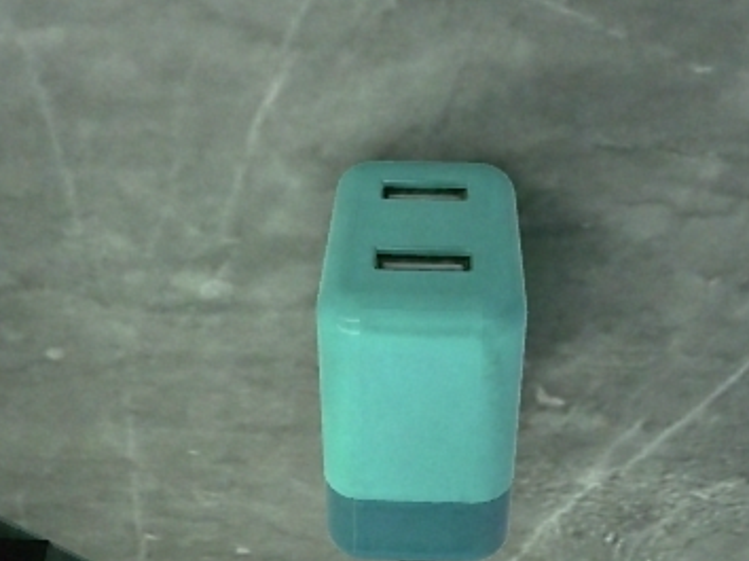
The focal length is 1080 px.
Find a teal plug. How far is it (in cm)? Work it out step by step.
Location: (445, 371)
Opposite edges: (319, 367), (522, 367)
Span in the image = 522 - 319 = 203 px
Real span ≈ 2.6 cm
Depth = focal length × real span / span in the image = 1080 × 2.6 / 203 = 13.8 cm
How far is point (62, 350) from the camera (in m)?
0.189
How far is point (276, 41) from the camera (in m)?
0.156
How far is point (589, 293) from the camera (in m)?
0.179
